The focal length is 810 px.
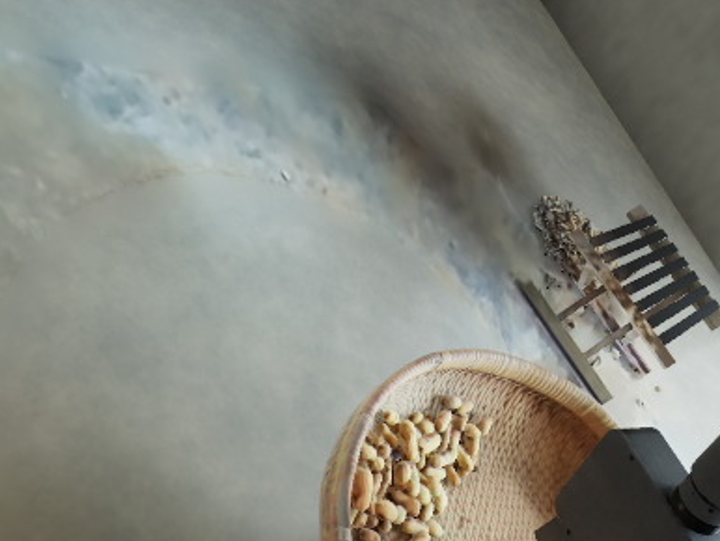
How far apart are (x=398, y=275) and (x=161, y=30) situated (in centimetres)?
67.7

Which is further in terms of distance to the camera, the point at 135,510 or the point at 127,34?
the point at 127,34

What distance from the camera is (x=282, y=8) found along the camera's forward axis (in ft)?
6.39

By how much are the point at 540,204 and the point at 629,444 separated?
4.966ft

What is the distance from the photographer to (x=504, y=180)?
208.0cm

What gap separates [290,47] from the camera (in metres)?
1.87

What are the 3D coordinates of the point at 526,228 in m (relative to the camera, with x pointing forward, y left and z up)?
(2.008, -0.415, 0.104)

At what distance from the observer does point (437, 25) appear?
236.2cm

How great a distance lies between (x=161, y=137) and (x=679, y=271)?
116.8 cm

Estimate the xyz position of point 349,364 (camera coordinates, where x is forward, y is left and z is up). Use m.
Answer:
(1.412, 0.018, -0.166)

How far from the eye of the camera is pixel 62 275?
3.929ft

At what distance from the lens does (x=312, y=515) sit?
1.19 meters

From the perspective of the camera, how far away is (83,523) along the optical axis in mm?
1006

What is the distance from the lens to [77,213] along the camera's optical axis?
1.28m

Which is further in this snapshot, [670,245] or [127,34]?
[670,245]

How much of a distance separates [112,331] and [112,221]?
20.6 centimetres

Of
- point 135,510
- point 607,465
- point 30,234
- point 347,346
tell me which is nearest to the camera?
point 607,465
